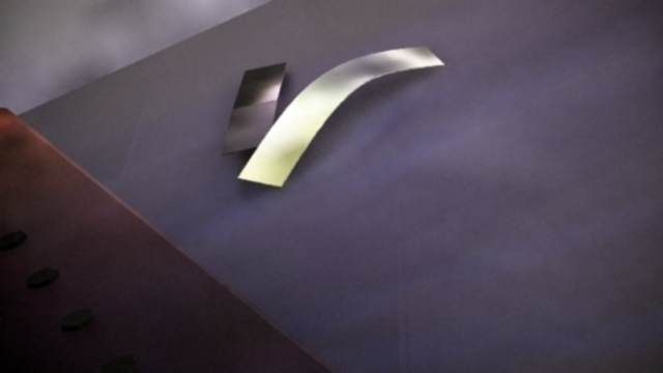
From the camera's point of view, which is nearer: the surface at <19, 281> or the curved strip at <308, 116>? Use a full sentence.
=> Weighing the surface at <19, 281> against the curved strip at <308, 116> for camera distance, the nearer is the surface at <19, 281>.
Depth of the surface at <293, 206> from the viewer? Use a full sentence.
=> The picture puts the surface at <293, 206> at a depth of 379mm.
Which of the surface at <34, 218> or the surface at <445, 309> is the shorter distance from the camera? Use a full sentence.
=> Between the surface at <445, 309> and the surface at <34, 218>, the nearer to the camera turns out to be the surface at <445, 309>.
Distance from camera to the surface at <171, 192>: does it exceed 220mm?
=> yes
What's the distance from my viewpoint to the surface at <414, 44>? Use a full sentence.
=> Along the camera's viewing axis, the surface at <414, 44> is 444mm out.
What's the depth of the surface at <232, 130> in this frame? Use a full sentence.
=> As far as I can tell, the surface at <232, 130> is 418mm from the camera.
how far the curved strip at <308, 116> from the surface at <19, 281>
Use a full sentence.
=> The direct distance between the curved strip at <308, 116> and the surface at <19, 281> works out to 83mm.
